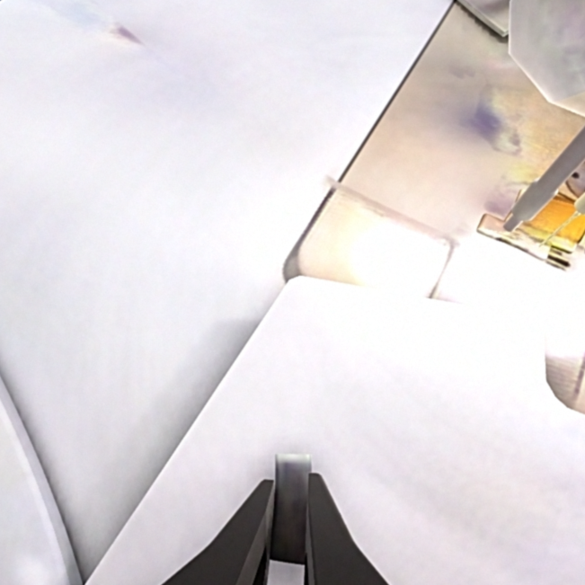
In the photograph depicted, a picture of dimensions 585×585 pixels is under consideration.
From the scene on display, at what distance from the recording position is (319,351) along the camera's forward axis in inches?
5.32

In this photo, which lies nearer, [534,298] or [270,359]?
[270,359]

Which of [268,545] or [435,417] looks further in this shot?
[435,417]

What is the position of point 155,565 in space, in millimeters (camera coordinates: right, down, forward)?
(-39, 79, 112)

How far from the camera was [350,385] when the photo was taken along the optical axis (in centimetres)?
13.1

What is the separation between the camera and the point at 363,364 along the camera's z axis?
134 millimetres

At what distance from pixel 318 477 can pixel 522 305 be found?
11.4cm

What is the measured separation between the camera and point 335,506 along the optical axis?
0.080 metres

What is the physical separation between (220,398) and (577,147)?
137 mm

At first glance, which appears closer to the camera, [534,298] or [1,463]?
[1,463]

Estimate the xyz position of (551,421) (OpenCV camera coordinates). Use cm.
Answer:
(9.1, 4.5, 13.3)

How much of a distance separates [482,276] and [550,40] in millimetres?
98

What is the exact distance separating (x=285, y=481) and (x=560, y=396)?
0.110 m

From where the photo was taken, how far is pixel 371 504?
0.120 metres

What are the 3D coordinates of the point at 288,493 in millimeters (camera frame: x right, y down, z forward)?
(-1, 53, 101)

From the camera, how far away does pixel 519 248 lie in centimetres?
16.1

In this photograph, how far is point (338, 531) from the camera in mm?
69

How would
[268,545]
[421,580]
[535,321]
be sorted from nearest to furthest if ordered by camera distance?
[268,545]
[421,580]
[535,321]

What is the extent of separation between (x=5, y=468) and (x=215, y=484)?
2.78 inches

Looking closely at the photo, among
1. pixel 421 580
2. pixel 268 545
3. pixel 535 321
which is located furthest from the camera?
pixel 535 321

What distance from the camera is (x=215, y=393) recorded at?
0.132 meters

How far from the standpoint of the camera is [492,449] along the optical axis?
127 mm

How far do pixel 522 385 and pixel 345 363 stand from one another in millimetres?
64
